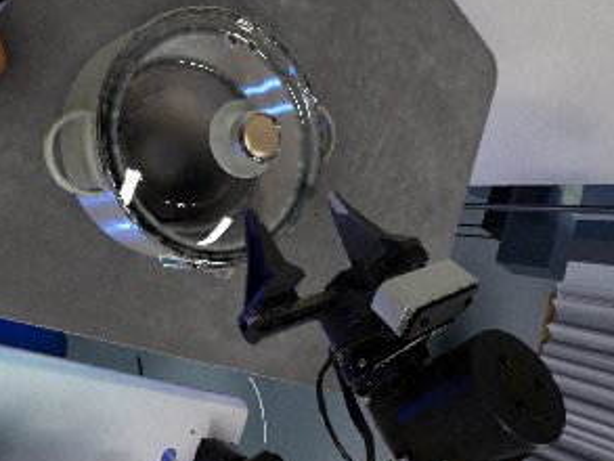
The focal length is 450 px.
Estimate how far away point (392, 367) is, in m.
0.283
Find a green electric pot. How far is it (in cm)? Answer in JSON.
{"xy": [80, 97], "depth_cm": 38.8}
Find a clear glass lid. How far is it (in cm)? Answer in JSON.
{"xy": [208, 107], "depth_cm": 38.4}
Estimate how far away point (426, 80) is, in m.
0.837
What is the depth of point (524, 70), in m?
1.014
